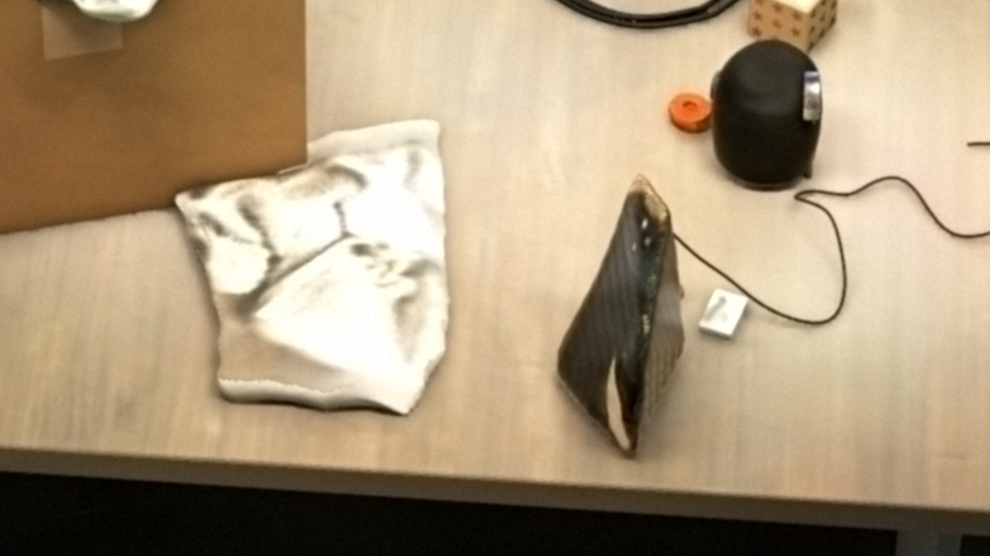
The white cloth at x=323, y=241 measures 0.6 feet across.
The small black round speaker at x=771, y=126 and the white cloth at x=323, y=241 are 1.2 feet apart.
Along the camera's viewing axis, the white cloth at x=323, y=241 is 13.3 feet out.
